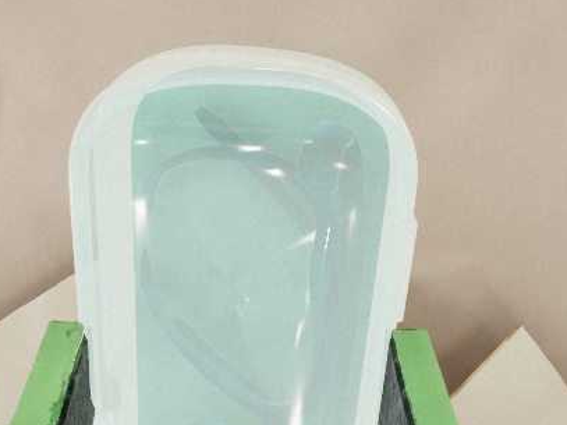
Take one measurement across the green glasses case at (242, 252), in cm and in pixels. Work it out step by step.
Physical size ≈ 6.0 cm
Opposite edges: (73, 252), (413, 252)
Size in pixels = 413 - 73 = 340 px
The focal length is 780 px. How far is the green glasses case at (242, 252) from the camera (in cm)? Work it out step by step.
Distance = focal length * physical size / size in pixels = 780 * 6.0 / 340 = 13.8 cm
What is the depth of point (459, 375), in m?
0.382
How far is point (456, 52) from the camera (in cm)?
30.6
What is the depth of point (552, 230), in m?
0.336
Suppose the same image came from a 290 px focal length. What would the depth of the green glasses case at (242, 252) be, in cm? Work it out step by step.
Distance = focal length * physical size / size in pixels = 290 * 6.0 / 340 = 5.1 cm
